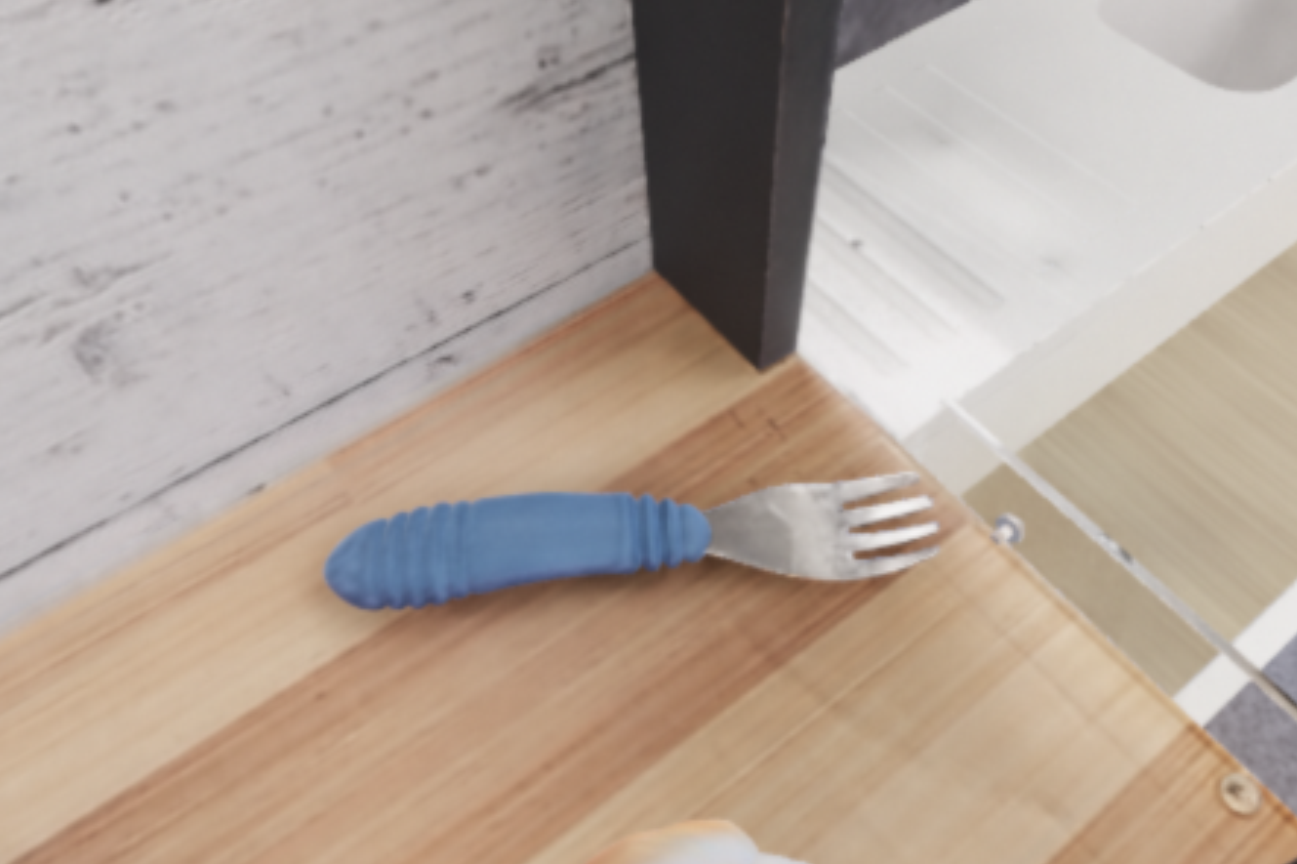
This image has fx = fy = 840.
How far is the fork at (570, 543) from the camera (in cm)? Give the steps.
Real size ≈ 12.2 cm
Endpoints: (325, 560), (880, 523)
Apparent size = √((880 - 325)² + (560 - 523)²) = 556 px
Distance from the camera = focal length × real size / apparent size = 840 × 12.2 / 556 = 18.4 cm
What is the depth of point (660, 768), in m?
0.17
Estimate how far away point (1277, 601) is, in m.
0.31
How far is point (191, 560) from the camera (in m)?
0.19
